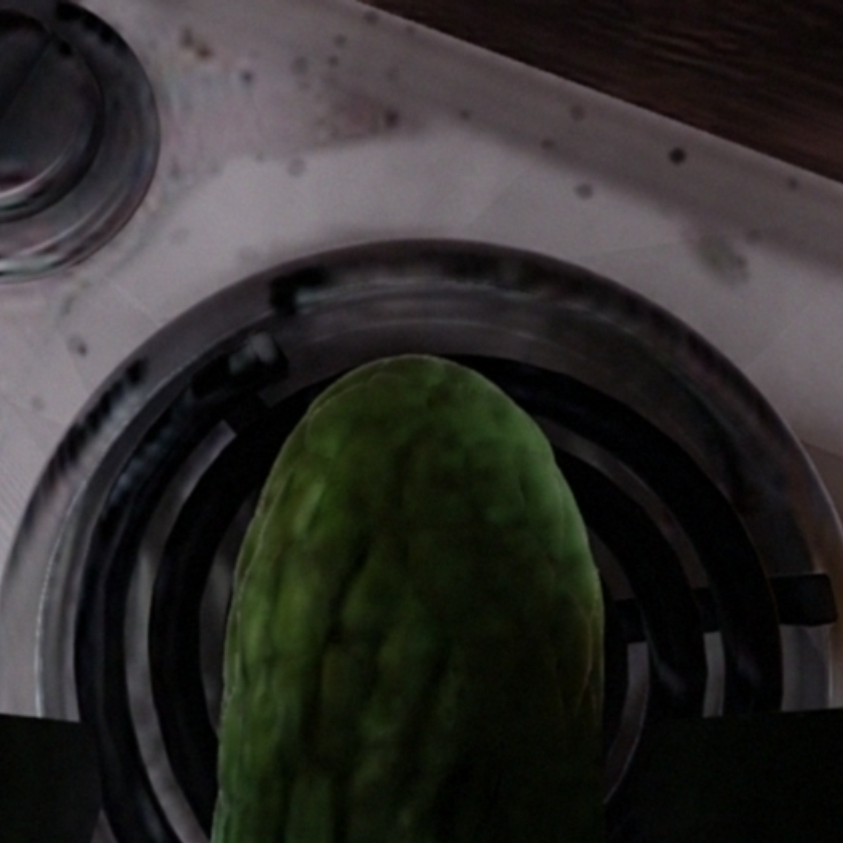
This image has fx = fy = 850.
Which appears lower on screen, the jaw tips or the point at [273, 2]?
the jaw tips
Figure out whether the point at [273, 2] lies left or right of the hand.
left
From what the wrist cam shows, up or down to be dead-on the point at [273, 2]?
up
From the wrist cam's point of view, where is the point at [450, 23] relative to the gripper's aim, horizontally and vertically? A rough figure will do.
1 inch to the right; 3 inches up
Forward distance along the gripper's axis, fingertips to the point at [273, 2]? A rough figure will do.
4 inches
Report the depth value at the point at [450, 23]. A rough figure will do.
6 inches
